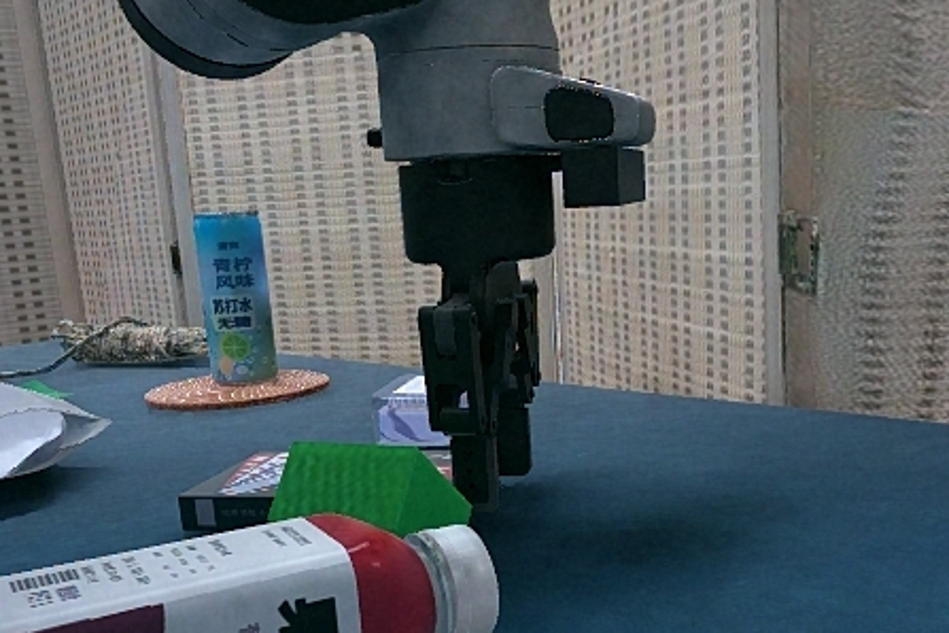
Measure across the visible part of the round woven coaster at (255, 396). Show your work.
True size ≈ 15.2 cm
Edges: (144, 398), (328, 383)
Size in the image = √((328 − 144)² + (398 − 383)²) = 185 px
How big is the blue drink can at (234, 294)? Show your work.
True size ≈ 14.6 cm
Edges: (225, 212), (245, 386)
Size in the image = √((245 − 225)² + (386 − 212)²) = 175 px
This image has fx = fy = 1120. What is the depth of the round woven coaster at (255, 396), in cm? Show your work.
Depth = focal length × true size / size in the image = 1120 × 15.2 / 185 = 92.0 cm
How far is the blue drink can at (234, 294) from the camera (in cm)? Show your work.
Depth = focal length × true size / size in the image = 1120 × 14.6 / 175 = 93.4 cm
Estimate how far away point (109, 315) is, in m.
1.65
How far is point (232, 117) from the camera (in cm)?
132.3
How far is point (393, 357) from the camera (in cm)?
133.7
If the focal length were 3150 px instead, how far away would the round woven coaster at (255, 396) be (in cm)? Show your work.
Depth = focal length × true size / size in the image = 3150 × 15.2 / 185 = 258.8 cm
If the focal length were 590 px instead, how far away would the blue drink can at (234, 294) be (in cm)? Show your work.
Depth = focal length × true size / size in the image = 590 × 14.6 / 175 = 49.2 cm
